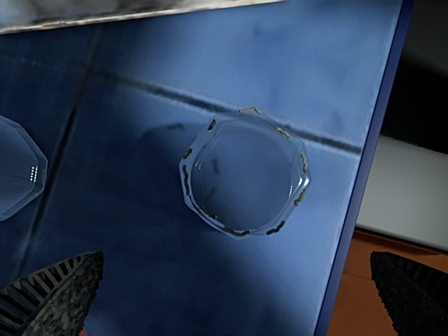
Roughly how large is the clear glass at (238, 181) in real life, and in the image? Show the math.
True span ~ 6.1 cm
Endpoints: (208, 223), (281, 125)
Span in pixels = sqrt((281 - 208)**2 + (223 - 125)**2) = 122 px
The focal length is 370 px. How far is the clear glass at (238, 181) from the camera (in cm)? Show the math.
Distance from the camera = focal length * true span / span in pixels = 370 * 6.1 / 122 = 18.5 cm
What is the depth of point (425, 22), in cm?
85.3
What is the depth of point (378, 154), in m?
0.827
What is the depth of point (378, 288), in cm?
12.7
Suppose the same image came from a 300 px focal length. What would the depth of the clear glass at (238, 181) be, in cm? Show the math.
Distance from the camera = focal length * true span / span in pixels = 300 * 6.1 / 122 = 15.0 cm
